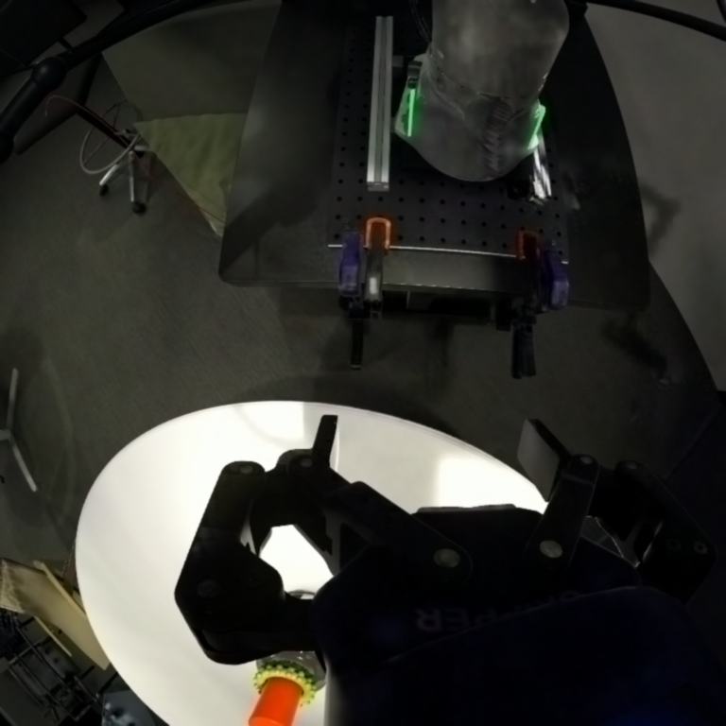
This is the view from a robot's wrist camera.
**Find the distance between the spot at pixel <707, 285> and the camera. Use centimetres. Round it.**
103 cm

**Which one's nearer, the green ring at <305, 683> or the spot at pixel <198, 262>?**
The green ring at <305, 683>

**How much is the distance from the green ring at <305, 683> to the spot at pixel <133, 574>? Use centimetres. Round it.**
34 cm

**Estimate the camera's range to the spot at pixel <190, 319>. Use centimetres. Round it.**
154 cm

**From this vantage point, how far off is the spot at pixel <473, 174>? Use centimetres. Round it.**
37 cm

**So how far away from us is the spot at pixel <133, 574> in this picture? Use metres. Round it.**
0.42 m

